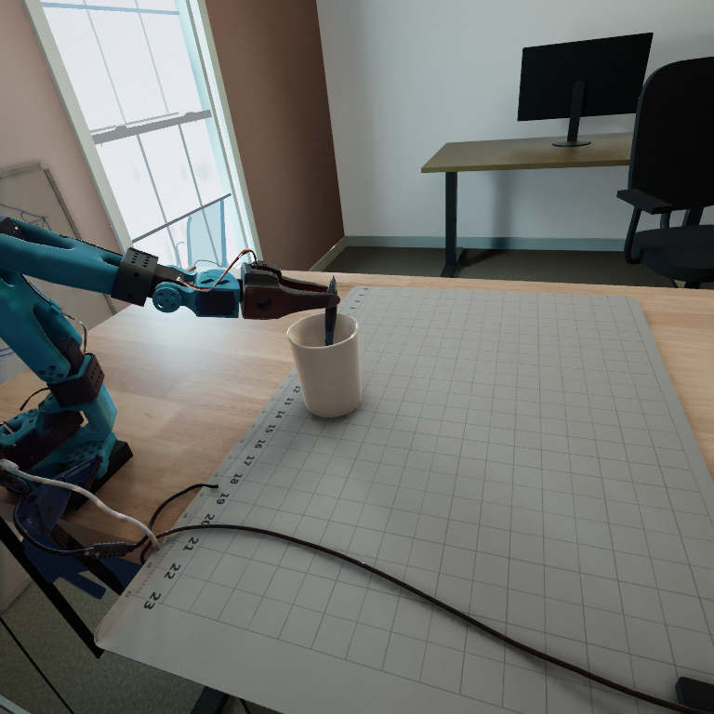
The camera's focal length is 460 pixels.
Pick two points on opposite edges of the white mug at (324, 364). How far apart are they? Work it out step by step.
Actual size ≈ 12.1 cm
Endpoints: (322, 313), (327, 417)
Size in pixels = sqrt((327 - 322)^2 + (417 - 313)^2) = 104 px
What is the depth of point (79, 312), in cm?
151.3
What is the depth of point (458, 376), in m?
0.570
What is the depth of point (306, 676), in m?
0.304
